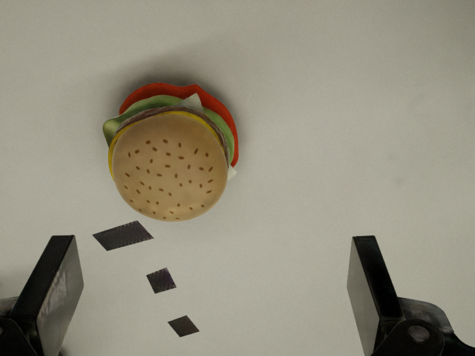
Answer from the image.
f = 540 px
Find the true width of the toy hamburger at 149,152.
Probably around 0.078 meters.

